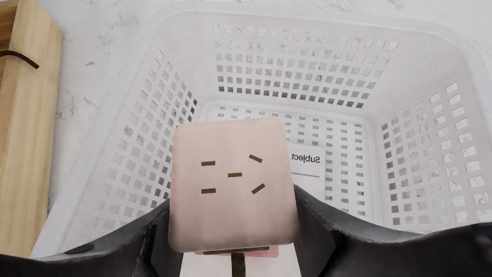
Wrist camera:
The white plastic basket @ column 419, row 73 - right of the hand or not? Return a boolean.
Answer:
True
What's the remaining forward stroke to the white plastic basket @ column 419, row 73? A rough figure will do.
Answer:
4 in
